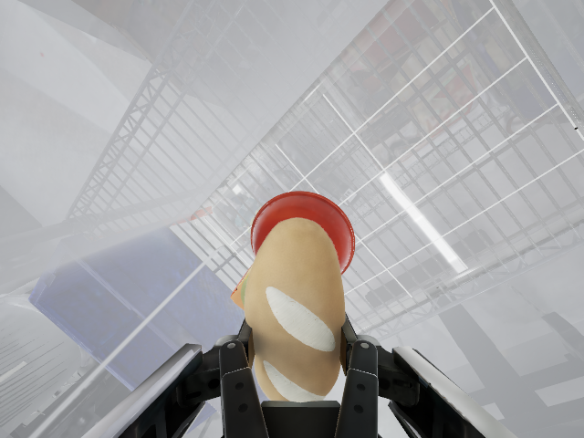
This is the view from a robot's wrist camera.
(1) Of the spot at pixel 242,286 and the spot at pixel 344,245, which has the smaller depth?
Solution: the spot at pixel 242,286
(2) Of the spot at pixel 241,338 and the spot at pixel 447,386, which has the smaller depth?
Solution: the spot at pixel 447,386
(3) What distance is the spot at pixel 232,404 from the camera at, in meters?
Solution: about 0.072 metres
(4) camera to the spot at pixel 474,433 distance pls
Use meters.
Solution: about 0.066 metres
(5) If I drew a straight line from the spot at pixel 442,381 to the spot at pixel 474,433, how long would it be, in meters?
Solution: about 0.019 metres
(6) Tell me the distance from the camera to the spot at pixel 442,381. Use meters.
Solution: about 0.085 metres
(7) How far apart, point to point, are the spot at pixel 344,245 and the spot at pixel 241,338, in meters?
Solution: about 0.192 metres
